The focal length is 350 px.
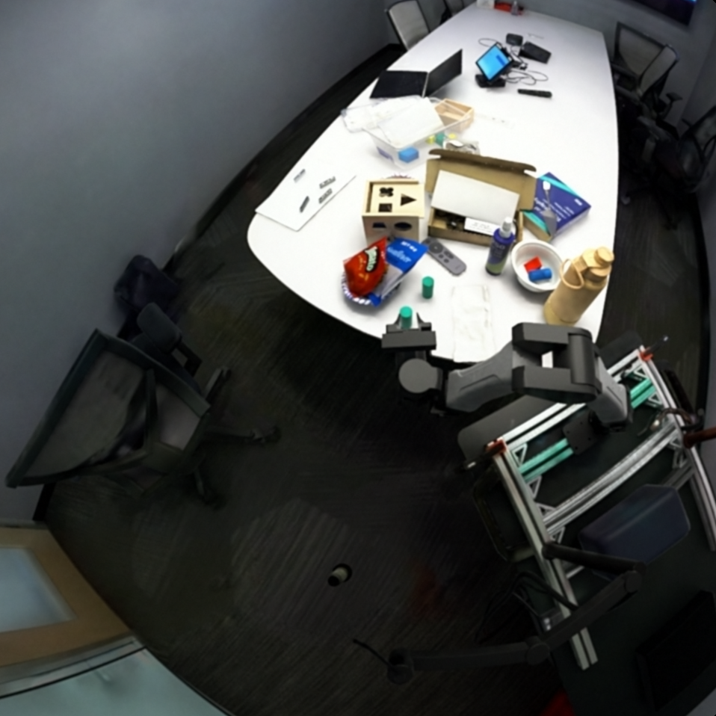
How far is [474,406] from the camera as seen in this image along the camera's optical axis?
0.568 m

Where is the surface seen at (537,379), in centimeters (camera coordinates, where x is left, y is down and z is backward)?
(-21.9, 2.6, -39.2)

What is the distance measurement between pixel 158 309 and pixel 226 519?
3.302 ft

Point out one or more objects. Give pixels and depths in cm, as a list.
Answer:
- blue book (564,205): 85.9 cm
- dark bag (137,293): 167.8 cm
- chair (119,392): 80.9 cm
- cardboard box (478,161): 84.1 cm
- wooden shape sorter cube (377,201): 82.8 cm

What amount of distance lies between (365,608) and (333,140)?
1.899m

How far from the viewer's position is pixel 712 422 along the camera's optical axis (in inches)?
43.99

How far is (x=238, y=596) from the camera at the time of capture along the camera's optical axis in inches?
51.61

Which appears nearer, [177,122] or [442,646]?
[442,646]

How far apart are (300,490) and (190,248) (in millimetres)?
1725

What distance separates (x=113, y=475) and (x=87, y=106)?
5.582 ft

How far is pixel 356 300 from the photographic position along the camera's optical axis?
32.75 inches

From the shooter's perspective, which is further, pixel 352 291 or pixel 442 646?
pixel 442 646

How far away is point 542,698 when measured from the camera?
36.16 inches

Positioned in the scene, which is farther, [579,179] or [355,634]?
[355,634]

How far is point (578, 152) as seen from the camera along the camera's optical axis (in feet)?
3.299

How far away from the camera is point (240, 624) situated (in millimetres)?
1256

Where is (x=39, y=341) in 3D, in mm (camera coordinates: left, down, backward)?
(1706, -88, -1336)

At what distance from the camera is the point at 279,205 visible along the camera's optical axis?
1049 millimetres
